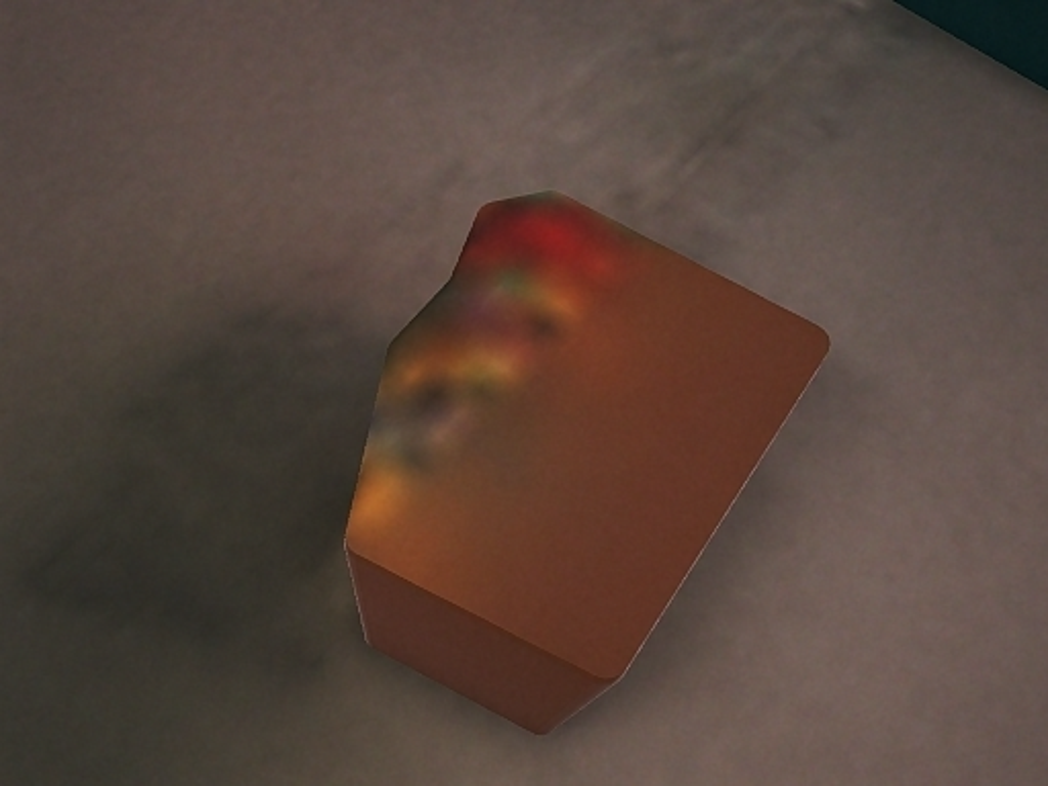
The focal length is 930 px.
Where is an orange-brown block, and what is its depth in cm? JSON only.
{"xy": [514, 381], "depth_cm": 35.0}
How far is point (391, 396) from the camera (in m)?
0.349
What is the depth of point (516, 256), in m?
0.374
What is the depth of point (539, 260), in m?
0.373
